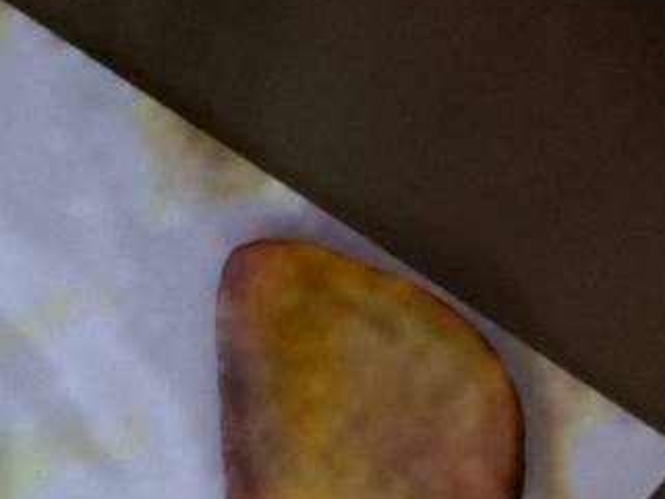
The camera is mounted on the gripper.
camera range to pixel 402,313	11 cm
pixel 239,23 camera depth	10 cm
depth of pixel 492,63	10 cm
